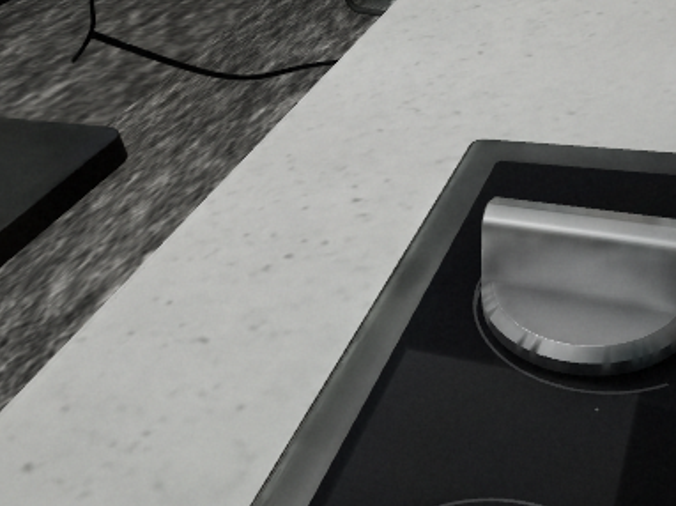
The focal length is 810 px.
Prompt: depth from camera for point [522, 391]
[inches]
Response: 5.7 inches

Prompt: Check if point [69, 131] is closer to camera than the stove knob at [637, 278]. Write 1 for yes and 0 for no.
Response: 0

Prompt: What's the straight distance from point [69, 131] over to the stove knob at [637, 278], in inches?
Response: 20.5 inches

Prompt: Less than 3 inches between the lens and point [13, 443]? Write 1 for yes and 0 for no.
Response: 0

Prompt: Estimate depth: point [216, 352]. [inches]
Response: 6.9 inches

Prompt: Which is at a greater distance from the camera, point [354, 483] or point [473, 22]?
Response: point [473, 22]

